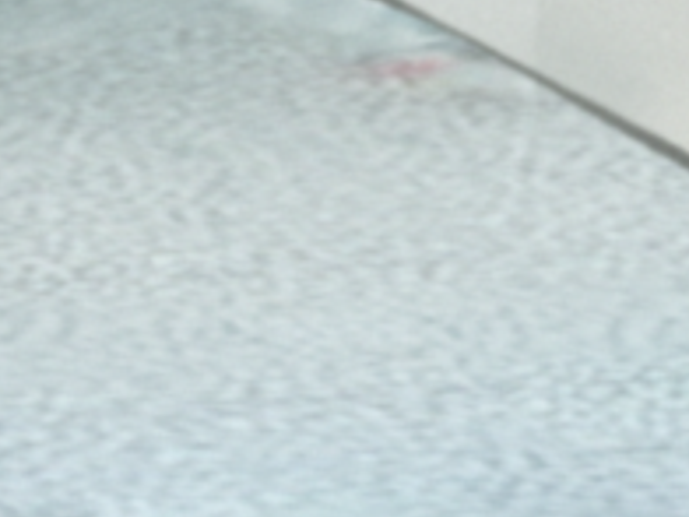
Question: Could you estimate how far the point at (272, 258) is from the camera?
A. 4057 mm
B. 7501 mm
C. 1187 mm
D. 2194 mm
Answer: C

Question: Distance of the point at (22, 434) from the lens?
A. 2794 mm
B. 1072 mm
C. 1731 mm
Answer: B

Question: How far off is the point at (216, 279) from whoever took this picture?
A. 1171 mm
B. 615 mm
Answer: A

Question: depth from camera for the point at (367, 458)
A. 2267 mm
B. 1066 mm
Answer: B

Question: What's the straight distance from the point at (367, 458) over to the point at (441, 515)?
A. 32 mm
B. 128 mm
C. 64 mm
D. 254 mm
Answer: A

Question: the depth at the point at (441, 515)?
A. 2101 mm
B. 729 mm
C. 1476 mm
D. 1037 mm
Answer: D

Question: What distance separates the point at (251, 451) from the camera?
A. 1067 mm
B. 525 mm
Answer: A

